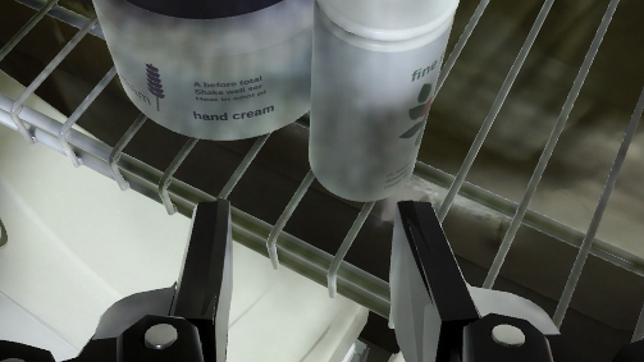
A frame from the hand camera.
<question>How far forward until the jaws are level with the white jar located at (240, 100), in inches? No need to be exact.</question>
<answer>Around 5 in</answer>
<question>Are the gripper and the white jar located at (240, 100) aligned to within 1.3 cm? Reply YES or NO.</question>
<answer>NO</answer>
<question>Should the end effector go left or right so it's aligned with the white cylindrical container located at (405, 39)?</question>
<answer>Right</answer>
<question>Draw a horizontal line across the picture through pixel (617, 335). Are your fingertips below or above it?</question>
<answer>Above</answer>
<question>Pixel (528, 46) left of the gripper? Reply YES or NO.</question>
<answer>NO</answer>
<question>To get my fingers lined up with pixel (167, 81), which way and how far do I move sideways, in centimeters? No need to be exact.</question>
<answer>5 cm left</answer>
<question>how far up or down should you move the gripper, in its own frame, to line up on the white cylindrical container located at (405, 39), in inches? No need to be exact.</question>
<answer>1 in up</answer>
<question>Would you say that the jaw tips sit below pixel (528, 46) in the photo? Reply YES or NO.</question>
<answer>YES</answer>
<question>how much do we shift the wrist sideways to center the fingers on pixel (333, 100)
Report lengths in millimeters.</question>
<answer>10 mm right</answer>
